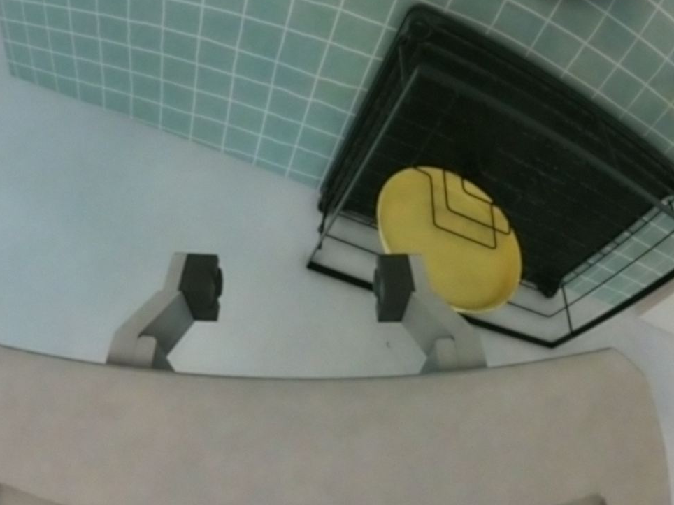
the spot at (343, 275) sideways distance from gripper (mm) ... right by 46
the spot at (303, 262) distance from fingertips (mm) ... 378
the spot at (343, 275) depth along approach from the jaw tips (mm) ... 225
